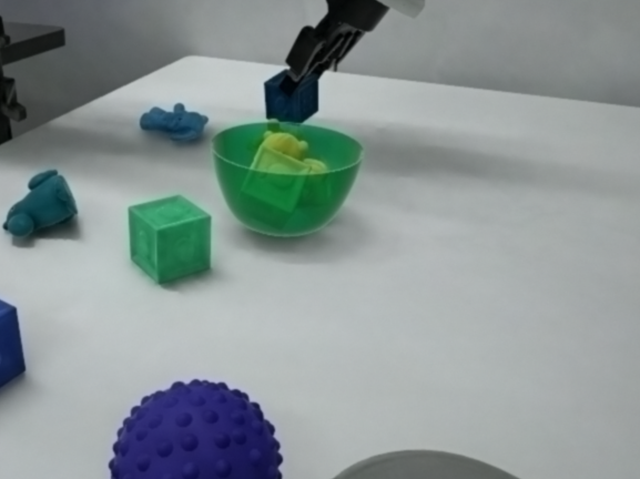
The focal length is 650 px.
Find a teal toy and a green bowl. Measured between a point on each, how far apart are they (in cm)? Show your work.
Teal toy: pixel (51, 199), depth ≈ 61.5 cm
Green bowl: pixel (246, 187), depth ≈ 59.1 cm
Difference across the image ≈ 18.5 cm
Depth difference = 61.5 − 59.1 = 2.4 cm
Total distance = √(difference across the image² + depth difference²) = √(18.5² + 2.4²) = 18.7 cm
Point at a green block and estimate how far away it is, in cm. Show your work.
Position in the image: (180, 231)
Opposite edges: (162, 198), (180, 278)
Apparent size = √((180 − 162)² + (278 − 198)²) = 82 px
True size ≈ 7.5 cm
Depth = focal length × true size ÷ apparent size = 650 × 7.5 ÷ 82 = 59.5 cm
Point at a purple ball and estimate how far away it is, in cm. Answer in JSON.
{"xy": [195, 451], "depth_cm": 29.0}
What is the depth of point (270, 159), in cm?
61.3
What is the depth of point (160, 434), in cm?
29.7
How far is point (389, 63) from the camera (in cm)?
124.1
